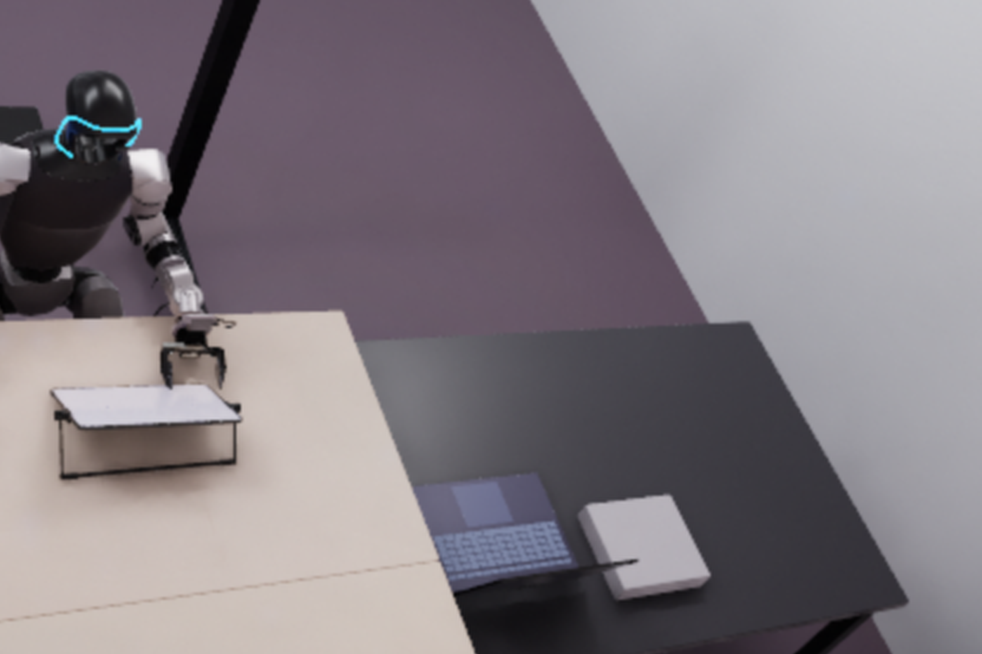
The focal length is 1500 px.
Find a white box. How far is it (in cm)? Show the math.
Location: (607, 525)
Edges: (623, 500), (664, 592)
Span in the image = √((664 - 623)² + (592 - 500)²) = 101 px
Actual span ≈ 20.5 cm
Distance = focal length × actual span / span in the image = 1500 × 20.5 / 101 = 304.5 cm
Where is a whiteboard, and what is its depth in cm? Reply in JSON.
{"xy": [159, 411], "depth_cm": 257.9}
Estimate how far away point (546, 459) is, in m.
3.154
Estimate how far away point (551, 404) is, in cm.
326.3
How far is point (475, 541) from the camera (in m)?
2.914
